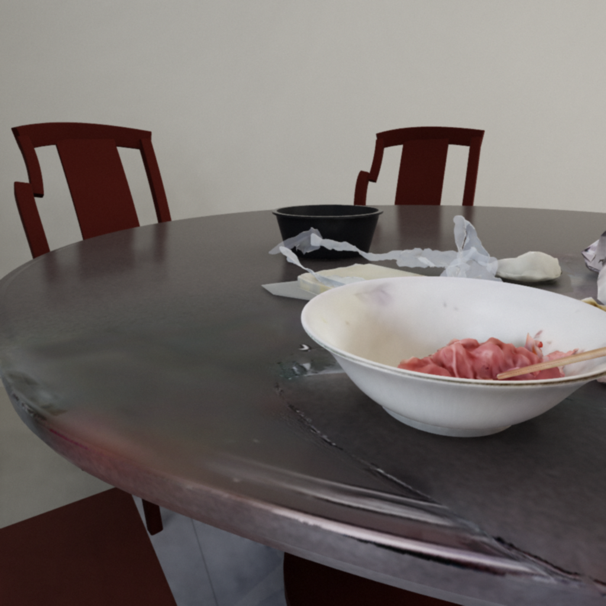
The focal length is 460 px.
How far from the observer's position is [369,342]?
1.038ft

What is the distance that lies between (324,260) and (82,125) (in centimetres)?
107.6

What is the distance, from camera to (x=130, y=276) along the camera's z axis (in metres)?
0.592

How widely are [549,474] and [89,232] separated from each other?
1.354m

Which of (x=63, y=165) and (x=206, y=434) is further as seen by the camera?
(x=63, y=165)

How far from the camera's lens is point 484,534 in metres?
0.185

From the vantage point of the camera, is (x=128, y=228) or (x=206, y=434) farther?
(x=128, y=228)

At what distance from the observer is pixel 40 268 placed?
643 mm

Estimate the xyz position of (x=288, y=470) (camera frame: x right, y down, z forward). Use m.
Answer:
(-0.007, 0.081, 0.222)

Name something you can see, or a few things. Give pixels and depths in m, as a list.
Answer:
- light wooden stick (528, 369): 0.240 m

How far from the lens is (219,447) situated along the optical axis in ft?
0.788

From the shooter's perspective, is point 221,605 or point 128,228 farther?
point 128,228

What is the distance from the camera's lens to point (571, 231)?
0.901 m

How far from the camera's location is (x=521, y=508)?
0.645 feet

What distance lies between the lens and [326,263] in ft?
2.136

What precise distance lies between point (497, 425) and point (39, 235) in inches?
49.95

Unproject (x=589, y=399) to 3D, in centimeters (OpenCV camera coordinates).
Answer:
(17.7, 6.0, 28.2)

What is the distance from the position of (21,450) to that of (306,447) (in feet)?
5.204
